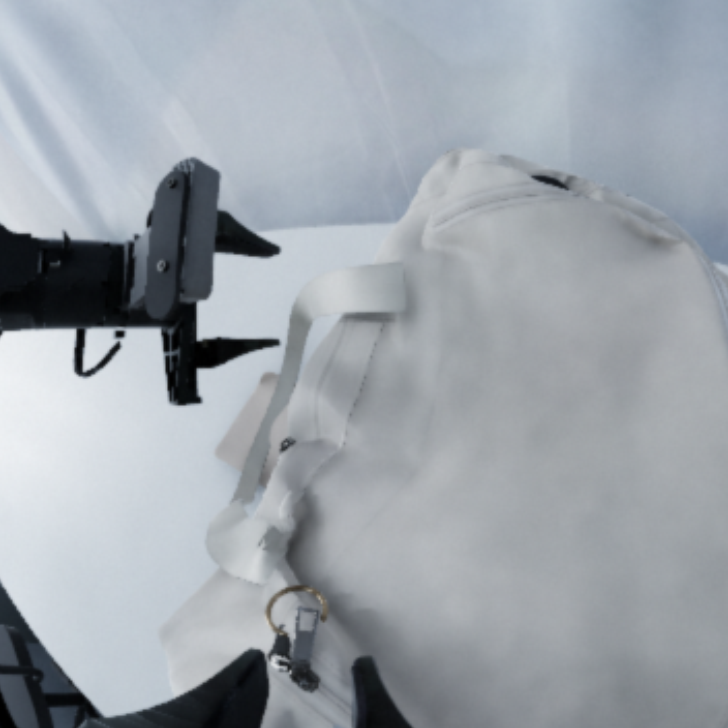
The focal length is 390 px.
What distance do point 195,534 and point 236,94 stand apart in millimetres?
556

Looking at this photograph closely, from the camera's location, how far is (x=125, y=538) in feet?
1.223

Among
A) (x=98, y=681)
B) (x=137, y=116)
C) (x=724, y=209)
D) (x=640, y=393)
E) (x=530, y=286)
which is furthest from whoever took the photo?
(x=137, y=116)

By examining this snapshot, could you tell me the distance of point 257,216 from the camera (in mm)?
640

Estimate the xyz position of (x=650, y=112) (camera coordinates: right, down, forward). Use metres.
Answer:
(0.305, -0.285, 0.279)

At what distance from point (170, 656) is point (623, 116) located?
61.8 cm

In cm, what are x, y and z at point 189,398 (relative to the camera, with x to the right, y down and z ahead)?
(-11.9, 2.1, 24.6)

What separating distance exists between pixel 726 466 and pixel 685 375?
0.160 ft

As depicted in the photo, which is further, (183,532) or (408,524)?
(183,532)

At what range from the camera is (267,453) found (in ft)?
1.212

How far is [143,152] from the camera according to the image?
1.788ft

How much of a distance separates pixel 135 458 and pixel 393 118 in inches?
21.19

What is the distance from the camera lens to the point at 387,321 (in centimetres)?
30.5

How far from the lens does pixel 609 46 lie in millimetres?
241

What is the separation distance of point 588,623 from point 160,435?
481 millimetres

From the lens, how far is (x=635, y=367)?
0.518 feet

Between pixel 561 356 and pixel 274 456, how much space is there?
0.918 feet

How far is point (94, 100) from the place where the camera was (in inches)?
17.52

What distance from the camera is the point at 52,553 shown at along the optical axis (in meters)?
0.393

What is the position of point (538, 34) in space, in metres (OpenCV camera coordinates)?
(0.171, -0.340, 0.265)

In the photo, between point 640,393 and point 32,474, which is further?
point 32,474

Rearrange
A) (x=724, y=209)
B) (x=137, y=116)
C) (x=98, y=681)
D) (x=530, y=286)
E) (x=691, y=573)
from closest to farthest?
(x=691, y=573) < (x=530, y=286) < (x=98, y=681) < (x=724, y=209) < (x=137, y=116)

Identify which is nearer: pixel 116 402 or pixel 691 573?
pixel 691 573
